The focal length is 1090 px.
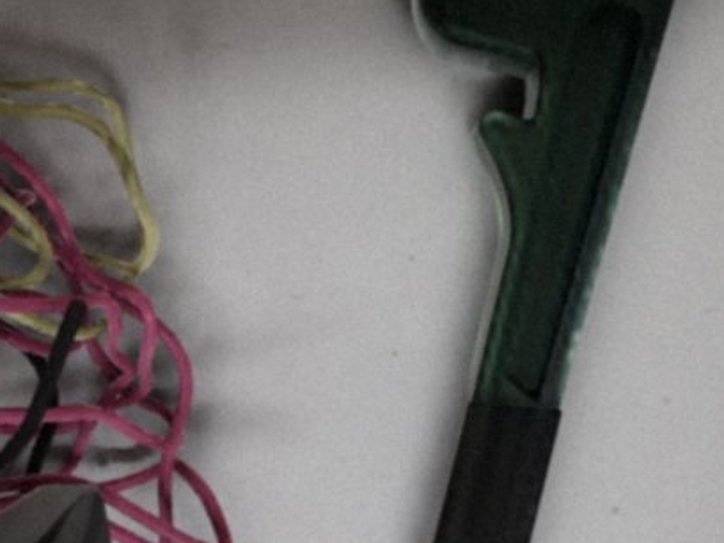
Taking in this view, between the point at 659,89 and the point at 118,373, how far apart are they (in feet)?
0.498

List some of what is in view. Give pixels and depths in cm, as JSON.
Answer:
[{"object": "yellow cable", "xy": [123, 164], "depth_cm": 21.2}, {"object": "green pipe wrench", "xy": [582, 6], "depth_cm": 25.1}]

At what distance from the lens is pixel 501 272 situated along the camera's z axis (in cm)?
25.1

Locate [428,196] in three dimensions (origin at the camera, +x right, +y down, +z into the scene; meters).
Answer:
(0.017, -0.019, 0.270)

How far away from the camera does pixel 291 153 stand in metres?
0.270

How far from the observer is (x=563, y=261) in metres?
0.252

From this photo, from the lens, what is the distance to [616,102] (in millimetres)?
254

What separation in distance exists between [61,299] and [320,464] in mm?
83

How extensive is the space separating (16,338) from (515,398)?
0.367 ft

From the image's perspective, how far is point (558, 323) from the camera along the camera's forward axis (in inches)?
9.82

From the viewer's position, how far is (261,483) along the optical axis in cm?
26.7

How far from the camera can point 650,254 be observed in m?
0.270

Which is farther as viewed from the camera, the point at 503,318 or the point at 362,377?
the point at 362,377

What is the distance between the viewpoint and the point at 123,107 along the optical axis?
269 millimetres

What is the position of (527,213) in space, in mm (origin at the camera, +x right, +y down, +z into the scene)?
(38, -13, 249)

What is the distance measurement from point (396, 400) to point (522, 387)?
0.111 ft
